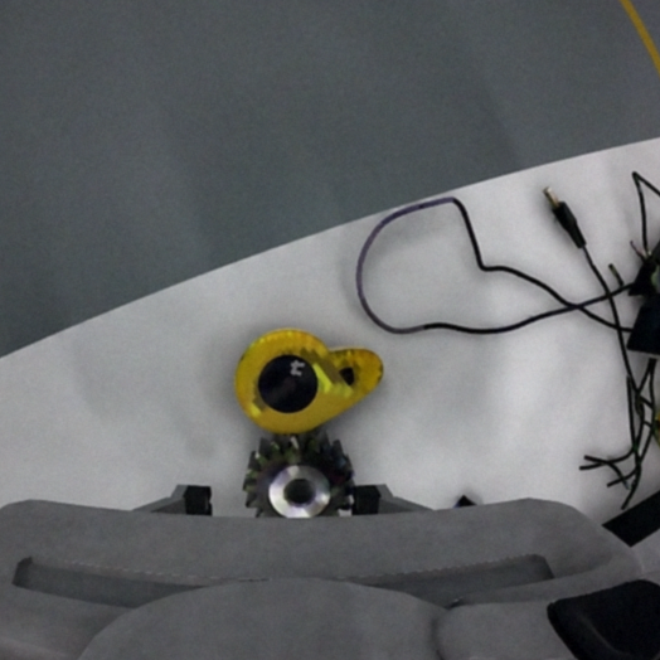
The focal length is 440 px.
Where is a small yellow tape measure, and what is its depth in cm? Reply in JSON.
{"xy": [297, 396], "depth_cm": 18.8}
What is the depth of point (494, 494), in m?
0.209
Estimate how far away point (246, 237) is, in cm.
97.0
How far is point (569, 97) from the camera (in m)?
0.916
